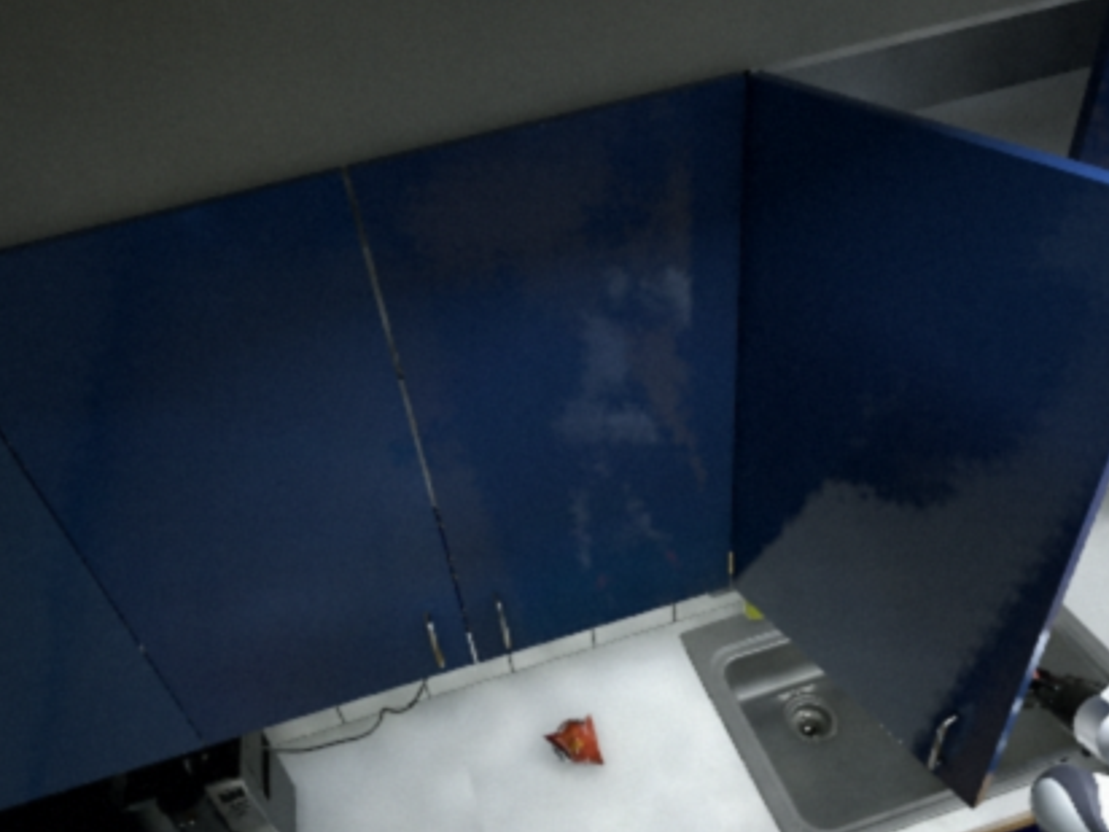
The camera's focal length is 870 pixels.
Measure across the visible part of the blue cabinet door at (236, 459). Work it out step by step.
Real span ≈ 42.9 cm
Endpoints: (54, 509), (406, 413)
Apparent span = √((406 - 54)² + (509 - 413)²) = 365 px
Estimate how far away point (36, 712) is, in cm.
121.5
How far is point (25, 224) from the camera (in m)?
0.851
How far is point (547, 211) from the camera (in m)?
0.959
